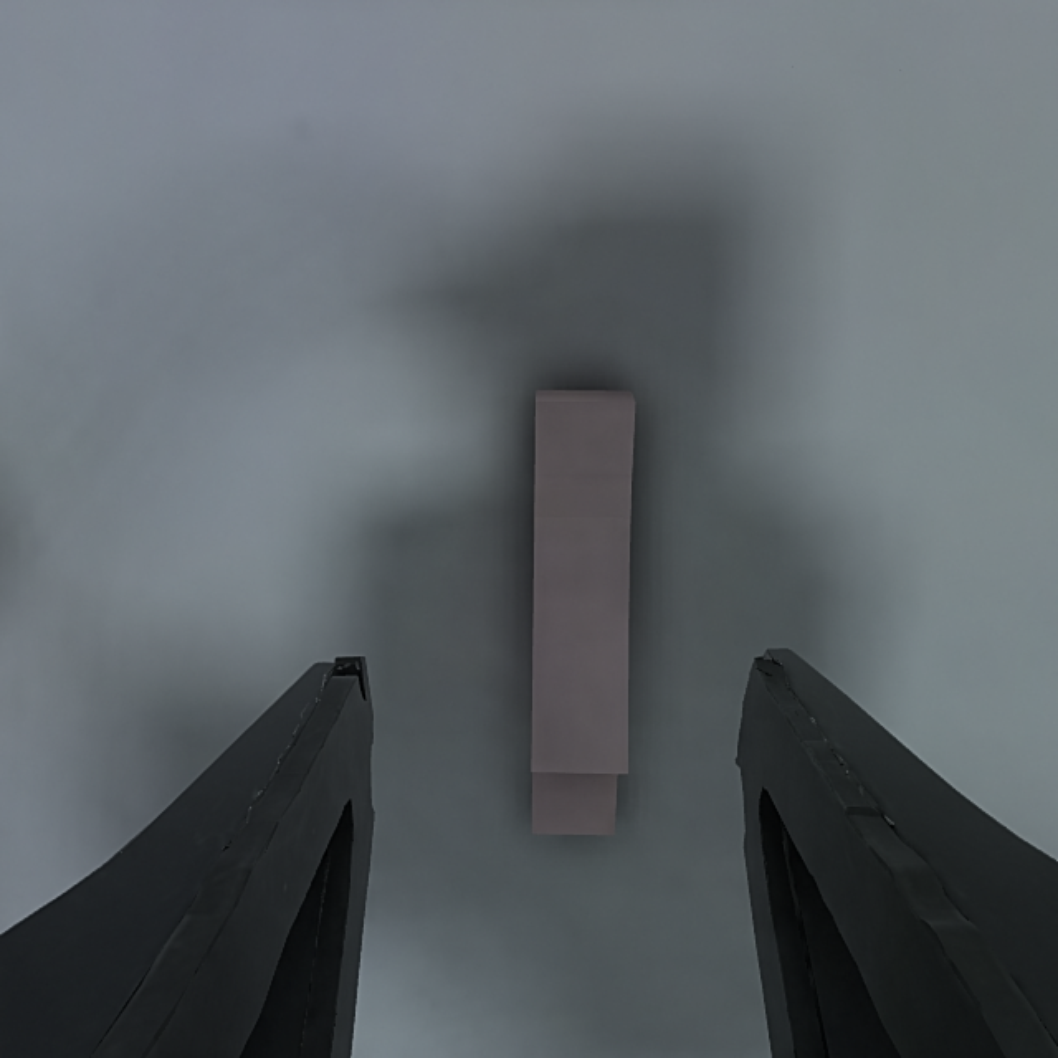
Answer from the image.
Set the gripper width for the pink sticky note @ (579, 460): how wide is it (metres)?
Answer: 0.020
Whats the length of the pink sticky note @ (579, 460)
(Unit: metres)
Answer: 0.075
